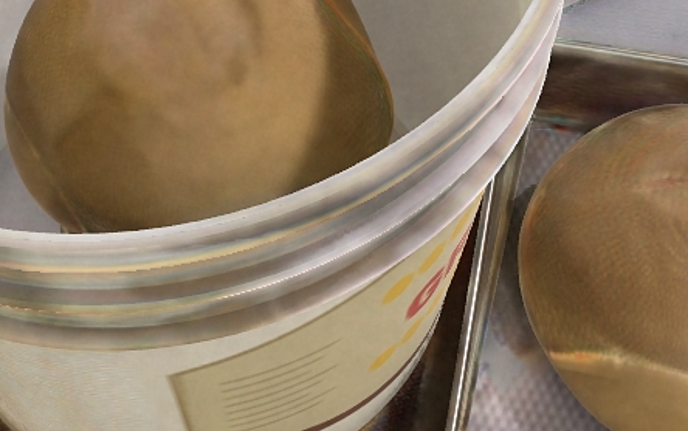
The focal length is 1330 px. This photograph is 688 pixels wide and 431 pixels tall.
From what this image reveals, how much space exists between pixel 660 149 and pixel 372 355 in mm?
120

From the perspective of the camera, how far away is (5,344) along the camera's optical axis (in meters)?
0.323

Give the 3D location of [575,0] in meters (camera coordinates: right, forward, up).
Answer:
(0.091, 0.529, 0.085)

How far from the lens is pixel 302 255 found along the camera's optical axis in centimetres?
28.9

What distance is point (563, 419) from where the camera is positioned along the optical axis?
17.41 inches

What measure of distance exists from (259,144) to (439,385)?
0.121 metres

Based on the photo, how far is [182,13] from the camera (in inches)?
14.78

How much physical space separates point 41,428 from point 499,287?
0.167 m

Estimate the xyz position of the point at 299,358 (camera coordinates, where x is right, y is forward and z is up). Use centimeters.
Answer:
(-1.2, 34.7, -3.7)

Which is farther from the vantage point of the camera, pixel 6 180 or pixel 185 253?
pixel 6 180

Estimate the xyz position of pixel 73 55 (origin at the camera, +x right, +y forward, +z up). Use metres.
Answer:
(-0.078, 0.378, 0.046)

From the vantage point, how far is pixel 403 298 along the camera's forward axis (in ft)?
1.178

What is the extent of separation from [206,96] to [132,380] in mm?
86

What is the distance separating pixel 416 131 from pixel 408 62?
0.627ft

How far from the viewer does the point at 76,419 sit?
1.216 ft

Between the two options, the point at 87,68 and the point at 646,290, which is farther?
the point at 646,290

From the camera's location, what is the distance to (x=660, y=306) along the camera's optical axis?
1.321 ft

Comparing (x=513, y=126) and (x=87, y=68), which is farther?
(x=87, y=68)

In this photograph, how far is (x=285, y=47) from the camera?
0.379 meters

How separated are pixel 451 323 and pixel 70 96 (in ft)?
0.525

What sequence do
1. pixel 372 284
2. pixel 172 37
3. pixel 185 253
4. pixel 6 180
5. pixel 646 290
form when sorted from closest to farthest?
1. pixel 185 253
2. pixel 372 284
3. pixel 172 37
4. pixel 646 290
5. pixel 6 180

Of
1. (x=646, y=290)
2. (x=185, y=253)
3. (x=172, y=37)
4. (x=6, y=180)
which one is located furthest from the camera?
(x=6, y=180)

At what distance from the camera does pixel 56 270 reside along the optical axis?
0.267 meters
